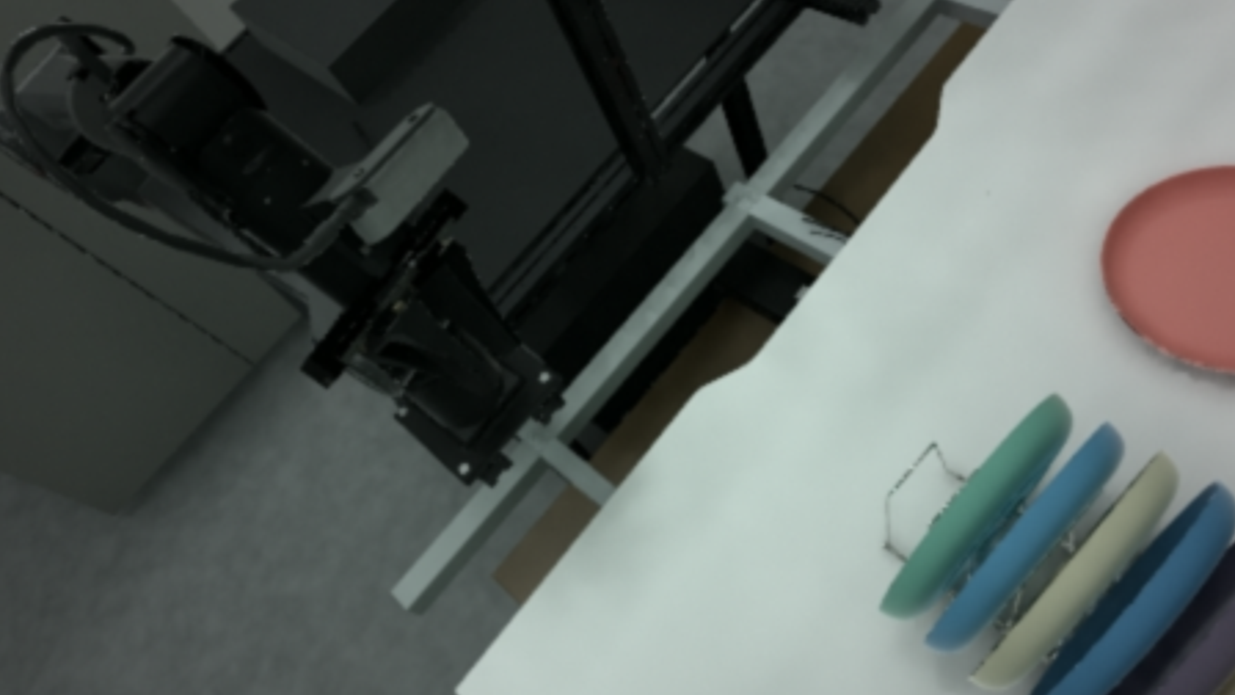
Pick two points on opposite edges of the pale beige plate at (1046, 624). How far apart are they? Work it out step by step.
Real size ≈ 17.8 cm
Edges: (990, 688), (1176, 466)
Size in the image = sqrt((1176 - 990)^2 + (688 - 466)^2) = 290 px
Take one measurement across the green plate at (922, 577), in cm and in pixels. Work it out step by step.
Real size ≈ 18.2 cm
Edges: (895, 617), (1066, 403)
Size in the image = sqrt((1066 - 895)^2 + (617 - 403)^2) = 274 px
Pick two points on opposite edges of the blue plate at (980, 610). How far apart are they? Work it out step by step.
Real size ≈ 18.1 cm
Edges: (937, 653), (1118, 435)
Size in the image = sqrt((1118 - 937)^2 + (653 - 435)^2) = 283 px
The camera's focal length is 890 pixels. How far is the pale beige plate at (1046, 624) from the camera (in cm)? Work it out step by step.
Distance from the camera = focal length * real size / size in the image = 890 * 17.8 / 290 = 54.6 cm
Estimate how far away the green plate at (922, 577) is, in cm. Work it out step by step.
Distance from the camera = focal length * real size / size in the image = 890 * 18.2 / 274 = 59.1 cm
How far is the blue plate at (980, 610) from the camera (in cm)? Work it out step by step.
Distance from the camera = focal length * real size / size in the image = 890 * 18.1 / 283 = 56.9 cm
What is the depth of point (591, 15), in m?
0.734
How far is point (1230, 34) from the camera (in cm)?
85.6
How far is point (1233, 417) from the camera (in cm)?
69.9
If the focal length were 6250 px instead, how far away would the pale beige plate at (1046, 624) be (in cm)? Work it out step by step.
Distance from the camera = focal length * real size / size in the image = 6250 * 17.8 / 290 = 383.6 cm
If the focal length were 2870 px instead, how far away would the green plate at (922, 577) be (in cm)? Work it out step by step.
Distance from the camera = focal length * real size / size in the image = 2870 * 18.2 / 274 = 190.6 cm
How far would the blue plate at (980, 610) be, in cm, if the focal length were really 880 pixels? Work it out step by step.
Distance from the camera = focal length * real size / size in the image = 880 * 18.1 / 283 = 56.3 cm
